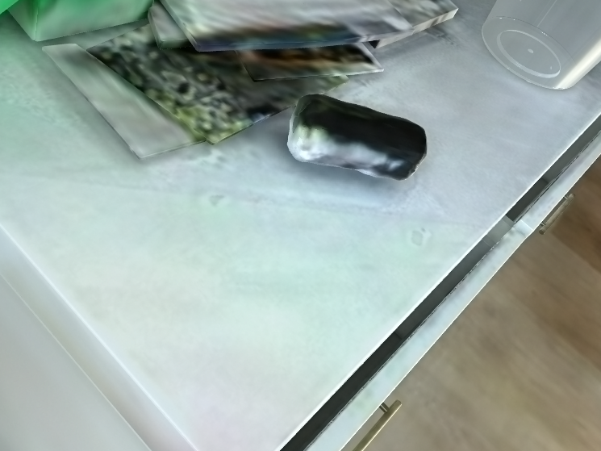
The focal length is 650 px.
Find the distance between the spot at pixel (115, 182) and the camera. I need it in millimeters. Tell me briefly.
It's 294 millimeters away.
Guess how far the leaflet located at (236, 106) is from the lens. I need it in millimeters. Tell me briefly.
Somewhere near 350 millimeters.
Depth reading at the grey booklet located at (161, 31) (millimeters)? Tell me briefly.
Around 355 millimeters.
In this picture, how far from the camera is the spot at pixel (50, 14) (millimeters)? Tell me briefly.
Roughly 320 millimeters.
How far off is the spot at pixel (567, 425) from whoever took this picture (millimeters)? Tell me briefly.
It's roughly 1096 millimeters from the lens.
